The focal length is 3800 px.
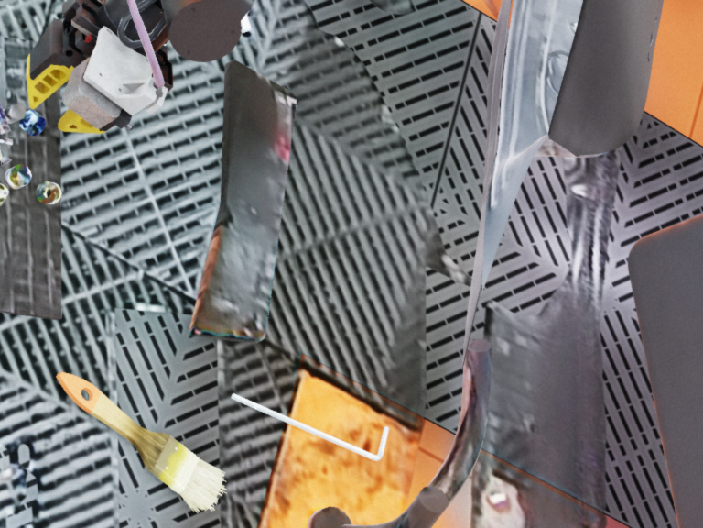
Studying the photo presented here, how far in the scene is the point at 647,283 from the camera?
10.164 feet

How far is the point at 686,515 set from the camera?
10.078ft

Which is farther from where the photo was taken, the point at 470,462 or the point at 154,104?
the point at 470,462

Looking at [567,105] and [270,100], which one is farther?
[270,100]

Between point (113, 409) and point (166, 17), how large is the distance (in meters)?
0.359

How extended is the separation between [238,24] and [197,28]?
0.105 ft

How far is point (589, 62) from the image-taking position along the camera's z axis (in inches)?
117.59

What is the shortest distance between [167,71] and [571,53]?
0.339 m

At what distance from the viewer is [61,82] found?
3.034 m

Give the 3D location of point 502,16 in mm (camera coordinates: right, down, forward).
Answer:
(125, -204, 3127)

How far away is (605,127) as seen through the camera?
3.067 metres

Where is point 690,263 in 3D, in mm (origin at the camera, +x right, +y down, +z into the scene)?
(273, 0, 3056)

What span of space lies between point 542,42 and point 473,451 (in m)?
0.344

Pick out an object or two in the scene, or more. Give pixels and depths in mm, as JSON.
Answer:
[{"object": "dark strip", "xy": [218, 302], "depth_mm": 3209}, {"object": "paintbrush", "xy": [205, 483], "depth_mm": 3153}]

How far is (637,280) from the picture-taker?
3.108 metres

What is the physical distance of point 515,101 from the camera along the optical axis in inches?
121.33

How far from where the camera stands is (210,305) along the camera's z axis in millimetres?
3203
